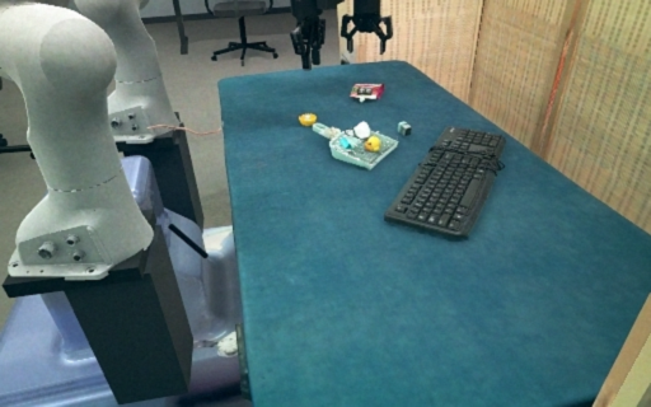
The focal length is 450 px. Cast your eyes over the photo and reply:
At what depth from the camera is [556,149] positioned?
4.746 feet

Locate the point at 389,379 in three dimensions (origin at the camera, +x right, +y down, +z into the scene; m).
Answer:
(0.081, 0.221, 0.567)

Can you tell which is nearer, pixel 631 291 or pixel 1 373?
pixel 631 291

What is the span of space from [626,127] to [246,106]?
1.041 metres

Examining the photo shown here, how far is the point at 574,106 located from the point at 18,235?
1.416m

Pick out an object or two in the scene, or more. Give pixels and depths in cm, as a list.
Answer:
- light green dustpan (369, 159): 102.0 cm
- black keyboard (465, 158): 100.4 cm
- drink pouch (364, 88): 138.1 cm

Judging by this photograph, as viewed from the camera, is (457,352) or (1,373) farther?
(1,373)

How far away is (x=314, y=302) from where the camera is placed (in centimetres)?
68.2

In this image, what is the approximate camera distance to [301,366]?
23.09 inches

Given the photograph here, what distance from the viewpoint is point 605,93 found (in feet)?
3.991

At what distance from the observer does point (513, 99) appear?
5.265 feet

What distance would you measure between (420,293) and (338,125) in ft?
2.127

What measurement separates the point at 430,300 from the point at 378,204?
27.0 centimetres

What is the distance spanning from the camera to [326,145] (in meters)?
1.124

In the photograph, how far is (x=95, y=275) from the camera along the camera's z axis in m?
0.705

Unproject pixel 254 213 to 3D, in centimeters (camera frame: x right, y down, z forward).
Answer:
(-13.8, 1.9, 88.5)

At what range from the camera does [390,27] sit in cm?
125.4

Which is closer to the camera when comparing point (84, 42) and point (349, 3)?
point (84, 42)
